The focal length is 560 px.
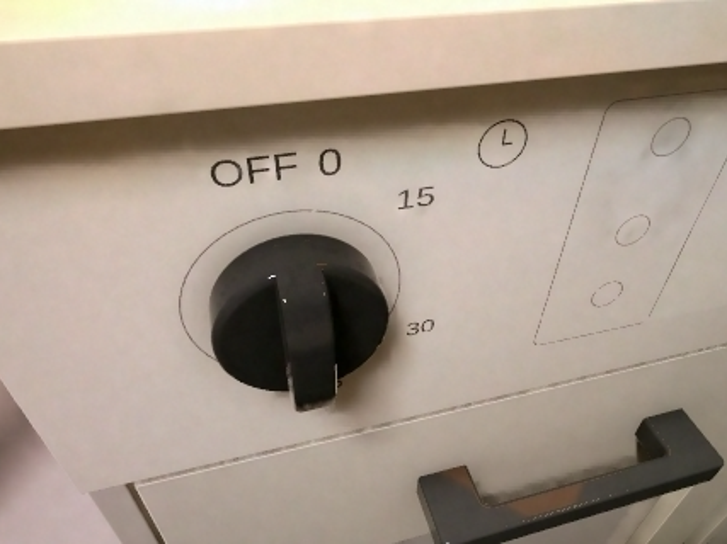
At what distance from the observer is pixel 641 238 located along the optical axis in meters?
0.15

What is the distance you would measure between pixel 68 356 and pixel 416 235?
8.2 cm

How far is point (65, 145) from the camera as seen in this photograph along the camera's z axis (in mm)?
96

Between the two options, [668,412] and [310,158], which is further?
[668,412]

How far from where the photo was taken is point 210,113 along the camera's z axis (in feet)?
0.32

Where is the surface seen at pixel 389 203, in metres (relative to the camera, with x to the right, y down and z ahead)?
(0.006, -0.015, 0.121)

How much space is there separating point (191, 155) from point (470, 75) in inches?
2.05

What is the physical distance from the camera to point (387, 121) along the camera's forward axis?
4.25 inches

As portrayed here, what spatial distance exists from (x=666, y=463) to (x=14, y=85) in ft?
0.77

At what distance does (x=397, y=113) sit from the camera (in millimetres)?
107

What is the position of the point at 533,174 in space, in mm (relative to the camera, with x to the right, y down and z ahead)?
(39, -22, 126)

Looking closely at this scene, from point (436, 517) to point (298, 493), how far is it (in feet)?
0.16

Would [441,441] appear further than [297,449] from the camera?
Yes

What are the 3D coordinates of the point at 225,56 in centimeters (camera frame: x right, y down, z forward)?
(-2.1, -3.3, 8.5)

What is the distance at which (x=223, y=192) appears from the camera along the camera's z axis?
109 millimetres

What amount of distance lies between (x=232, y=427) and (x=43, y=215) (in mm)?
80

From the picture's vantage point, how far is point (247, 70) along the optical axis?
3.44 inches

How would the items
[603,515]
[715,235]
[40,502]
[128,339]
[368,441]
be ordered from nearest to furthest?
1. [128,339]
2. [715,235]
3. [368,441]
4. [40,502]
5. [603,515]

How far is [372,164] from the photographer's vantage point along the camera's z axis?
0.372 ft

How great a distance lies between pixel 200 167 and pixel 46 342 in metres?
0.05

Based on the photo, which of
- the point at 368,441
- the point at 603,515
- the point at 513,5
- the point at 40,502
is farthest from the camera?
the point at 603,515

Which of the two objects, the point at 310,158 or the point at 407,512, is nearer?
the point at 310,158

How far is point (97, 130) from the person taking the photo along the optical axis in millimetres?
96
